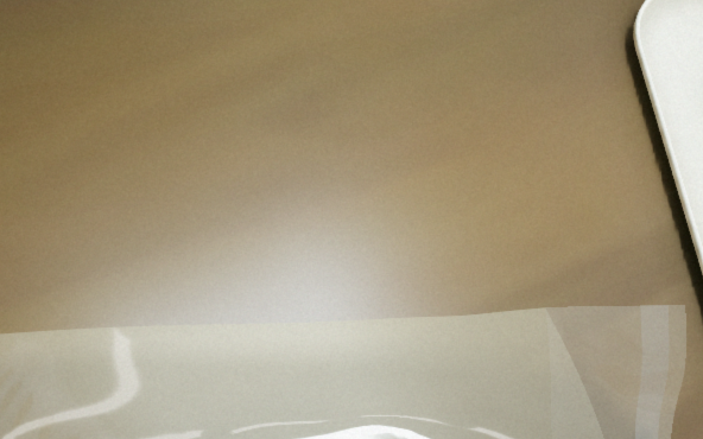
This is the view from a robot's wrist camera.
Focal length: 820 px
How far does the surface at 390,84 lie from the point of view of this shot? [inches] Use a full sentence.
In this image, the depth of the surface at 390,84 is roughly 13.8 inches.

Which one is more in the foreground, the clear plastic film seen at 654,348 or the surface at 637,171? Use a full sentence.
Between the clear plastic film seen at 654,348 and the surface at 637,171, the one that comes first in depth is the clear plastic film seen at 654,348.

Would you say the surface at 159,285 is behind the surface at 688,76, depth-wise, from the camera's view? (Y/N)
N

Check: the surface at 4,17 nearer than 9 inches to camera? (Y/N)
N

